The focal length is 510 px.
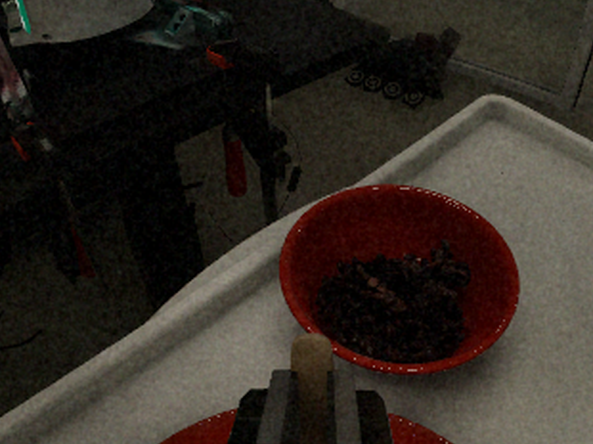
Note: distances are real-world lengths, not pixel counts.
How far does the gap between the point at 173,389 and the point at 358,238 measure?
18.2 cm

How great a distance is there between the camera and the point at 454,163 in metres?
0.492

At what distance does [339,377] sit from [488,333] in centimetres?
20.4

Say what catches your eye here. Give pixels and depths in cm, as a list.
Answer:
- coffee beans [389, 268]: 36.1 cm

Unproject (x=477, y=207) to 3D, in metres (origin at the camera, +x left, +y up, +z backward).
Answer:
(-0.166, 0.012, -0.447)

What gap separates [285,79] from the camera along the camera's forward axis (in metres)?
0.482

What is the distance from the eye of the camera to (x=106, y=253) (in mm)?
1382

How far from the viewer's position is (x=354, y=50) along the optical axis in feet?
1.730

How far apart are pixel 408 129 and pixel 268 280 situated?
1508 millimetres

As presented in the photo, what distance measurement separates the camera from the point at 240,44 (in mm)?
440

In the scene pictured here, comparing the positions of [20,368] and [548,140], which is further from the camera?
[20,368]

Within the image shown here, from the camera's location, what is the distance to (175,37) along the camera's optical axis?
1.744 feet

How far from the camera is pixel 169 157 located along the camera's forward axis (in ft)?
1.778

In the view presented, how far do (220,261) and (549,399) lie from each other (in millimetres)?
275

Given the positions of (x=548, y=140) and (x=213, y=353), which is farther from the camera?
(x=548, y=140)

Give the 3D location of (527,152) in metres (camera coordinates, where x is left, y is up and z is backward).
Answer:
(-0.248, 0.073, -0.506)

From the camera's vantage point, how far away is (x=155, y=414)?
314 mm

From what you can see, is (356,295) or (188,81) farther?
(188,81)
